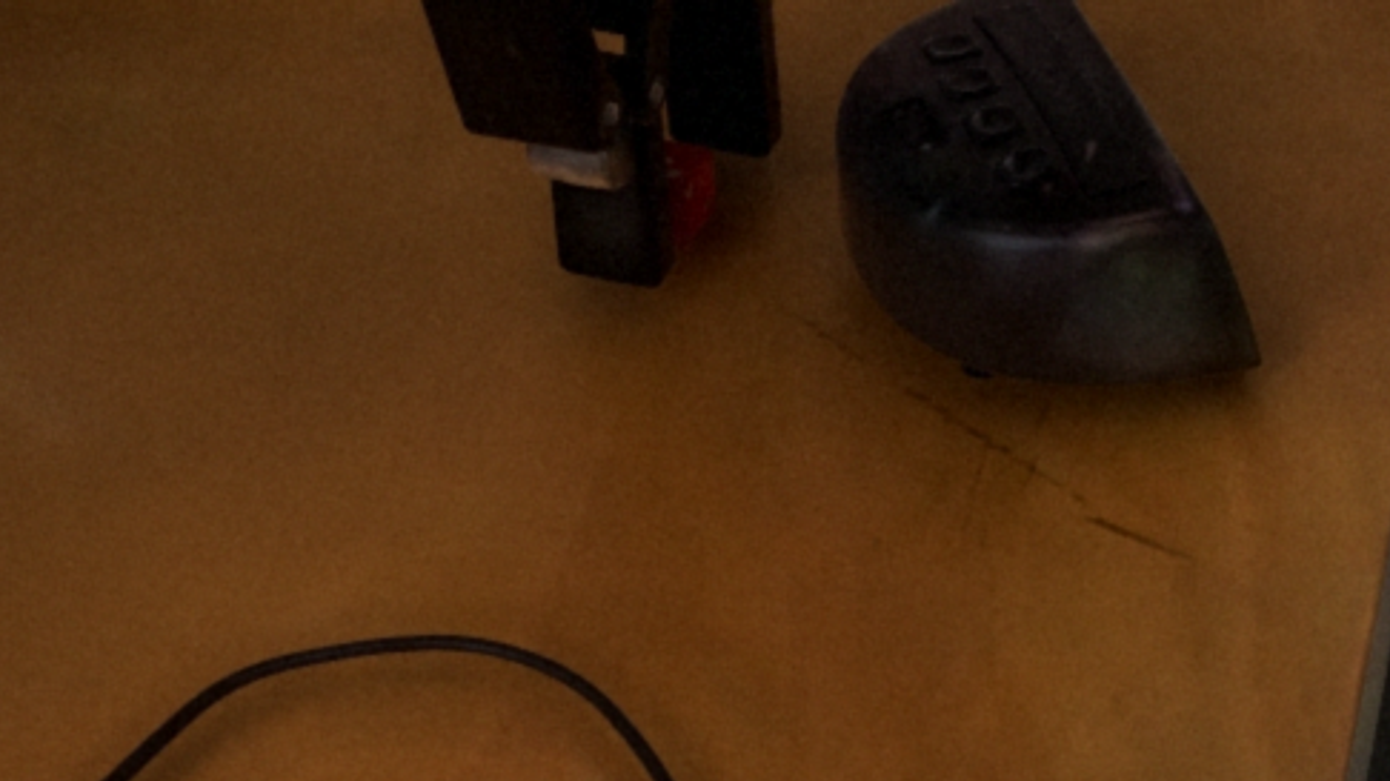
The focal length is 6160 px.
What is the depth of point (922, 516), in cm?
110.2
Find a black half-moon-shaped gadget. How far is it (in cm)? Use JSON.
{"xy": [942, 173], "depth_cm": 111.9}
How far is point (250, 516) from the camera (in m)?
1.113
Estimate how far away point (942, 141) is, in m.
1.125
